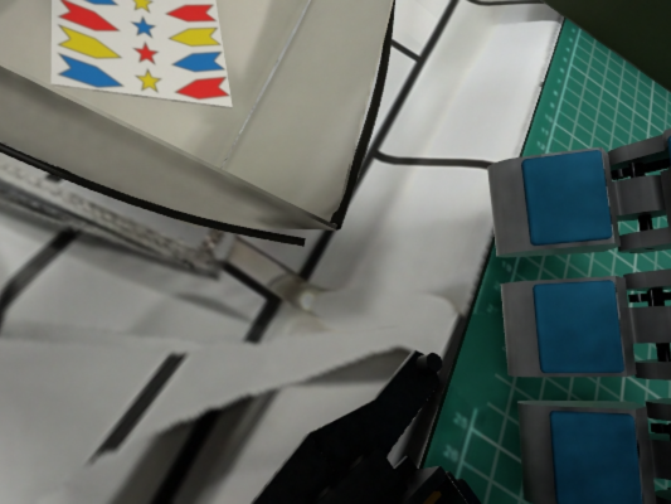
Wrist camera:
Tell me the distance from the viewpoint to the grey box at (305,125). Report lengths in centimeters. ~18.4 cm
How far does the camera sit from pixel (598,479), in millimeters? ~131 mm
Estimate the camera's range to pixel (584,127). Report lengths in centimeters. ~24.9 cm
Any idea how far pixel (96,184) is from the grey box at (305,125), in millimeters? ~73 mm
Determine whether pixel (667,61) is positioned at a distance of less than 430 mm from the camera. yes
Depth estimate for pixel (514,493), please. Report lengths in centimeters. ~14.9 cm
